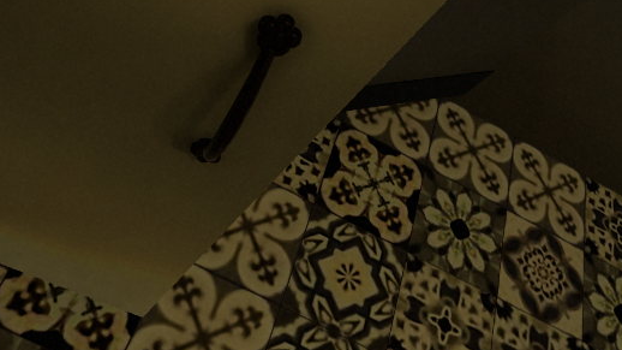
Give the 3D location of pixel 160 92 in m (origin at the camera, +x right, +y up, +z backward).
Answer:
(-0.080, 0.044, -0.278)

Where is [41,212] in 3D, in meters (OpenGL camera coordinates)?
(-0.246, -0.033, -0.475)

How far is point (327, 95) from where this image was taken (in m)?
0.253

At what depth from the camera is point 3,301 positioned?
2.419 ft

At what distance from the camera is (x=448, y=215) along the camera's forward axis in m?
1.146

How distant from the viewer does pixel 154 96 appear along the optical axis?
0.283 meters

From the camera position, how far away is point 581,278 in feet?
4.040

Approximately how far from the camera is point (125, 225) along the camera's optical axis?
1.488 ft

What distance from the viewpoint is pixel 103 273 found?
59.5 cm

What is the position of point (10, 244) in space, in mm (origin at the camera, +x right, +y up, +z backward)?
(-342, -77, -590)

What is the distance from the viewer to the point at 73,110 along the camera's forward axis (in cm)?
31.2

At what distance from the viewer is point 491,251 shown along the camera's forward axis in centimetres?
115.6
